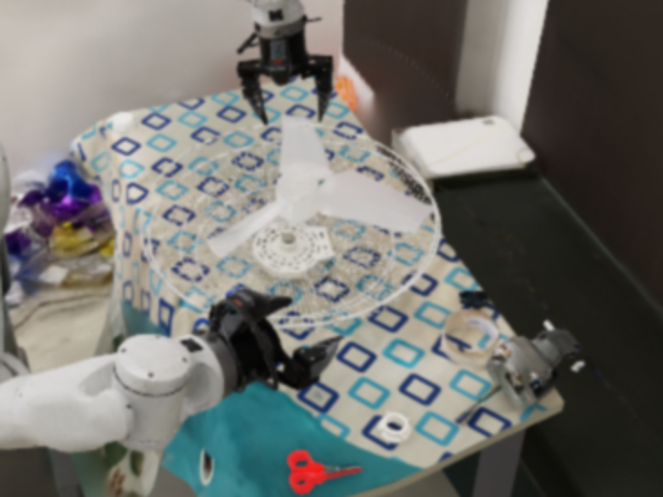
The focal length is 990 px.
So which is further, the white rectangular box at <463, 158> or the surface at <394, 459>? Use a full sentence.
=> Of the two, the white rectangular box at <463, 158> and the surface at <394, 459>, the farther is the white rectangular box at <463, 158>.
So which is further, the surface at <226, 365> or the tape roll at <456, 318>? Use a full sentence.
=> Of the two, the surface at <226, 365> and the tape roll at <456, 318>, the farther is the tape roll at <456, 318>.
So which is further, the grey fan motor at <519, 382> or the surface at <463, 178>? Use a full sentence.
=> Of the two, the grey fan motor at <519, 382> and the surface at <463, 178>, the farther is the surface at <463, 178>.
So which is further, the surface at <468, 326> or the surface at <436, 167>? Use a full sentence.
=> Of the two, the surface at <468, 326> and the surface at <436, 167>, the farther is the surface at <436, 167>.
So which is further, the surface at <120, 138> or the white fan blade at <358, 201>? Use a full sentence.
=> Of the two, the surface at <120, 138> and the white fan blade at <358, 201>, the farther is the surface at <120, 138>.
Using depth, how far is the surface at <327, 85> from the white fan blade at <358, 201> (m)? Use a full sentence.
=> The vector from the surface at <327, 85> to the white fan blade at <358, 201> has a length of 0.21m.
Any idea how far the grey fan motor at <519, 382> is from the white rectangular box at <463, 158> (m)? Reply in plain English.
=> Straight-line distance, the grey fan motor at <519, 382> to the white rectangular box at <463, 158>: 0.69m.
